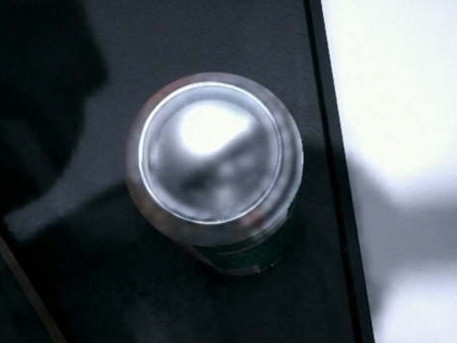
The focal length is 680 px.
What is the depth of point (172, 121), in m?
0.20
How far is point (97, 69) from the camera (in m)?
0.34
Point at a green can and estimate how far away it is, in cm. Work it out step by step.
Position in the image: (228, 207)
Edge pixels: (123, 162), (300, 182)
Span in the image = √((300 − 123)² + (182 − 162)²) = 178 px
Physical span ≈ 5.1 cm
Distance = focal length × physical span ÷ span in the image = 680 × 5.1 ÷ 178 = 19.5 cm
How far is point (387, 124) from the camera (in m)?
0.34
